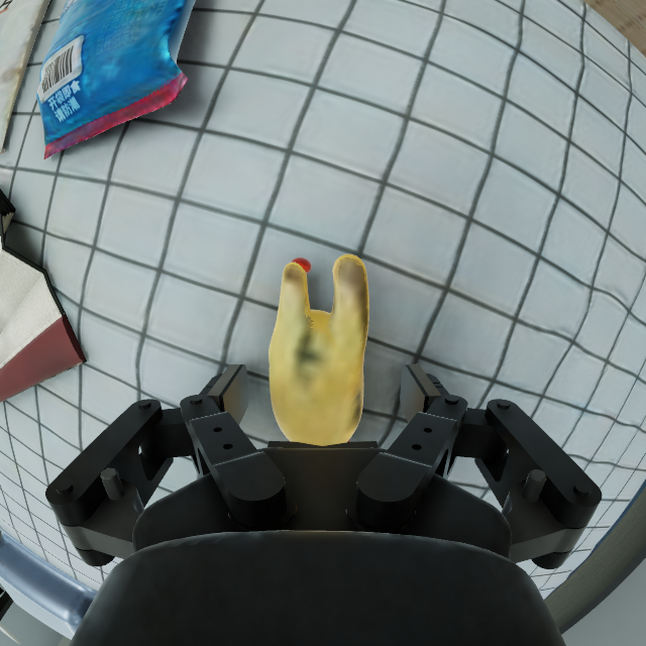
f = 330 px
Tell me how the hand must move, in its own frame, to be at pixel (332,27).
Answer:
4mm to the right, 182mm up, 9mm forward
Check: pixel (427,336) lies to the left of the end effector? True or false?
Answer:
false
In 3D, how far are the fingertips from pixel (203,328)?
Answer:
66mm
In image space from the wrist cam, does the gripper go up or down toward pixel (427,336)?
Answer:
up
Looking down the gripper's axis, how far ahead of the tips is pixel (427,336)?
Answer:
13mm
